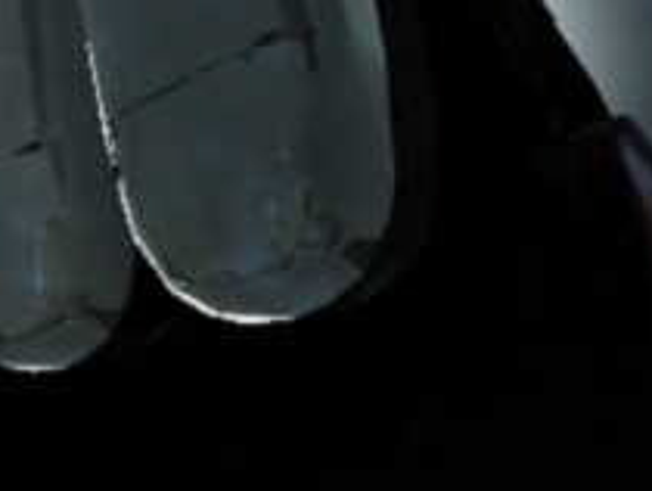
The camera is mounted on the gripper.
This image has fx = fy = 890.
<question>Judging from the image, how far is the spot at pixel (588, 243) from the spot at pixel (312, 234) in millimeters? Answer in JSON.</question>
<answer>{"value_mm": 35}</answer>
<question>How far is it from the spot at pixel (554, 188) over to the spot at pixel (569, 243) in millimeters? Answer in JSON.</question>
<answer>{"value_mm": 6}</answer>
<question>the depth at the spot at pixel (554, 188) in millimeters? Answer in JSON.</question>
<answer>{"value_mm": 75}</answer>
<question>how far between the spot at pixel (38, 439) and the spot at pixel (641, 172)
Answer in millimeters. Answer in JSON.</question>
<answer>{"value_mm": 61}</answer>
